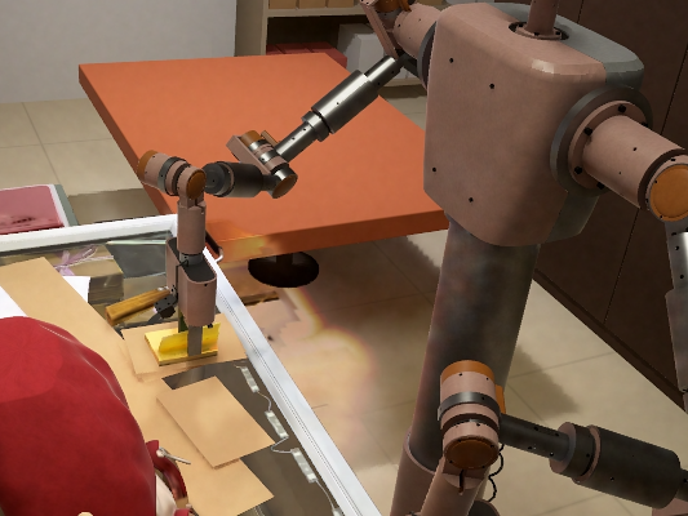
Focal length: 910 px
Estimate how far from the lens pixel (487, 50) is. Use centimetres.
130 cm.
From this vantage point, how far off is the paint scraper located at (146, 299) (centimetres)?
164 cm.
distance from camera to the flat tan rectangular sheet located at (209, 432) (centimetres)?
138 cm.
Which lies at a shorter distance from the camera: pixel (146, 465) or pixel (438, 36)?
Pixel (146, 465).
How far is pixel (528, 45) from me, looking through this camera (centimetres)?
129 cm.
Tell me: pixel (234, 439) or pixel (354, 106), which is nearer the camera?
Pixel (234, 439).
What distance separates the paint scraper located at (146, 299) from pixel (438, 36) (centimetres)?
69 cm.
